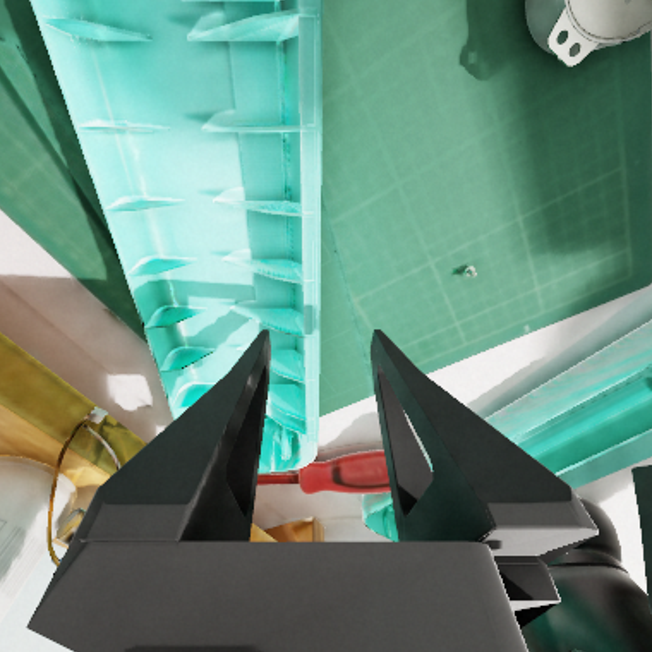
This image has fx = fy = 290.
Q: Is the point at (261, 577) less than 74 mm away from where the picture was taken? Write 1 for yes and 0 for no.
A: 1
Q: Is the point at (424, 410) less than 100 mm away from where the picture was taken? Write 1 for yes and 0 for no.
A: 1
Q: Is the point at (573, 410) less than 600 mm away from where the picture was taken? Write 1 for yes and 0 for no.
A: 1
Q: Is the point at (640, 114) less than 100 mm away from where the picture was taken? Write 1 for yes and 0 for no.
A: 0
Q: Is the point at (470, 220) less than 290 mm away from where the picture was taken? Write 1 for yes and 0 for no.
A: 1
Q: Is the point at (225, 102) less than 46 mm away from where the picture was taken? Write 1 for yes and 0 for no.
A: 0
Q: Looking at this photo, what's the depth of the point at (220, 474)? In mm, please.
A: 68 mm
